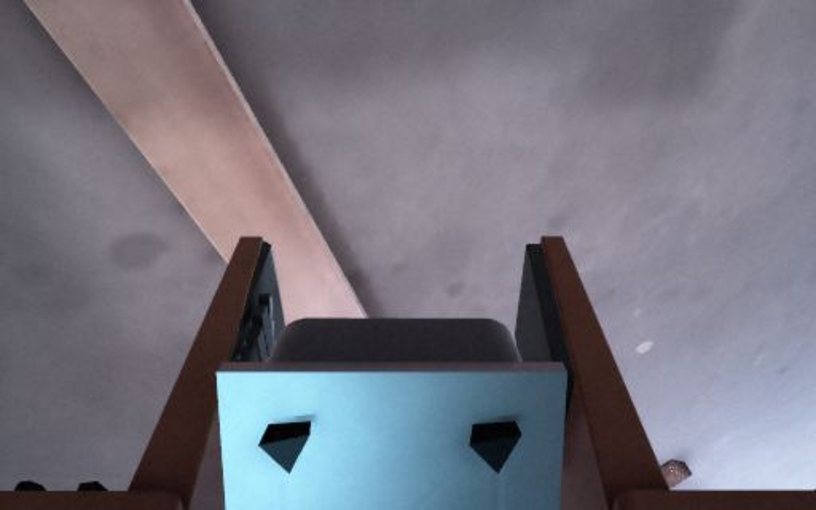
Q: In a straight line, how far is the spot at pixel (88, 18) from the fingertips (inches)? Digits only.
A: 5.4
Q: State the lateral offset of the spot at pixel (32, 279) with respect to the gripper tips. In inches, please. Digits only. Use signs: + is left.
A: 6.1
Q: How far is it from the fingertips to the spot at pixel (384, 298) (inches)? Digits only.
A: 9.5
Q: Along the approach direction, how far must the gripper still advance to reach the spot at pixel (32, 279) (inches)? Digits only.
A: 4.5
